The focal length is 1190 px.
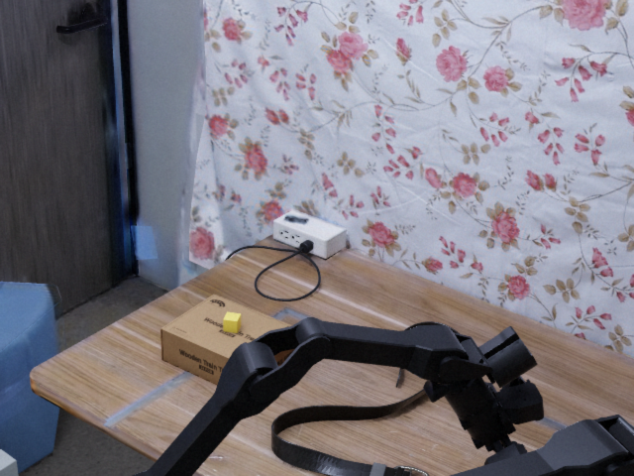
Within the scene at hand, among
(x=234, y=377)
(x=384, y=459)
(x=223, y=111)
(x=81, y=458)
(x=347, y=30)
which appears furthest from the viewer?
(x=81, y=458)

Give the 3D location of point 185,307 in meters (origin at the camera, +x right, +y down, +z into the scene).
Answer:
(-0.248, 0.132, 2.251)

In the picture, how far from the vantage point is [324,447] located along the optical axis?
1.89 m

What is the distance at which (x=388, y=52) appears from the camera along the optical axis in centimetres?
220.7

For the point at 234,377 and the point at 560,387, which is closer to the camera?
the point at 234,377

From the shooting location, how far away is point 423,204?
2304 millimetres

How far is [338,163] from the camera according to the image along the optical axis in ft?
7.88

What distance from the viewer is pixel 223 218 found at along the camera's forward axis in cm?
265.2

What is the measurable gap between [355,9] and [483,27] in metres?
0.27

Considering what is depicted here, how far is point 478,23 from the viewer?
81.65 inches

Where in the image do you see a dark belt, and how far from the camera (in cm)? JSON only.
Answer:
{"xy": [325, 460], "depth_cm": 184.3}

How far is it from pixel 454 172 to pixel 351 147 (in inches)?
9.29

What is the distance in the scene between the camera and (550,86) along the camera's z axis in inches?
80.54

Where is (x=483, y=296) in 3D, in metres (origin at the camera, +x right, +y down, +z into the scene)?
(0.323, 0.112, 2.302)

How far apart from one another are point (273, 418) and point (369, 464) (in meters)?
0.20

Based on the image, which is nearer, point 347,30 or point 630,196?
point 630,196

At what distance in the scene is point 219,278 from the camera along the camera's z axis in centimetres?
235.2

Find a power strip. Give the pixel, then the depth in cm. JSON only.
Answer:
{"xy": [333, 234], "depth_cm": 242.4}

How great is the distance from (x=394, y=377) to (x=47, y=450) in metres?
1.44
